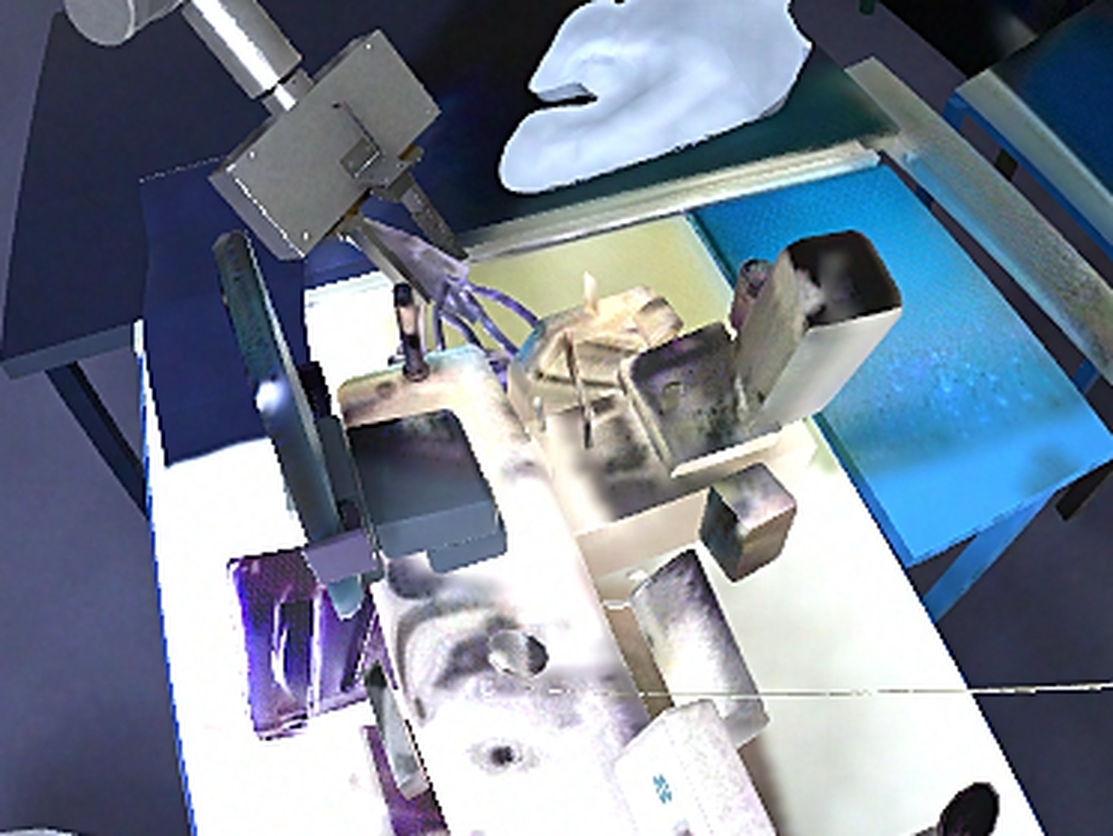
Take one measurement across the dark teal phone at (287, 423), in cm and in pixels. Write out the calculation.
Physical size ≈ 11.2 cm
Edge pixels: (228, 232), (322, 537)
Size in pixels = √((322 - 228)² + (537 - 232)²) = 319 px
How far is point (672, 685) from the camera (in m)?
0.355
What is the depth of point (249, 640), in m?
0.620
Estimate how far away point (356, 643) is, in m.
0.609
